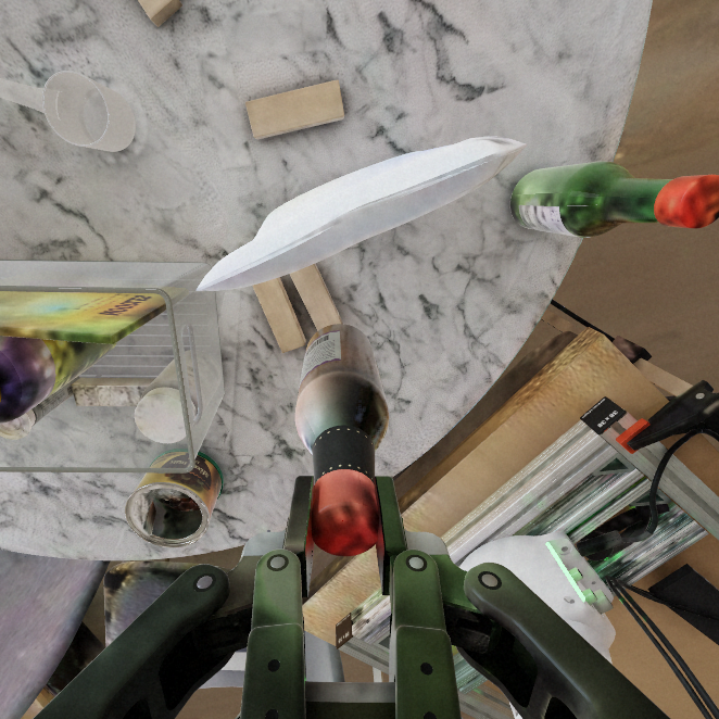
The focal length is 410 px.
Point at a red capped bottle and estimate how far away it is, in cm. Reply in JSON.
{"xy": [341, 424], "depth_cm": 17.9}
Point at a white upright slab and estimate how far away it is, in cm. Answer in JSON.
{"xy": [356, 204], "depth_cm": 14.8}
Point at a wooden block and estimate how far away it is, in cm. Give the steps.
Position in the image: (302, 109)
Endpoints: (249, 121), (342, 99)
Size in pixels = √((342 - 249)² + (121 - 99)²) = 96 px
Real size ≈ 7.5 cm
Distance from the camera = focal length × real size / size in pixels = 410 × 7.5 / 96 = 32.0 cm
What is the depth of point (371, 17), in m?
0.314
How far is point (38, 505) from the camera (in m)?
0.496
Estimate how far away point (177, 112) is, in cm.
33.6
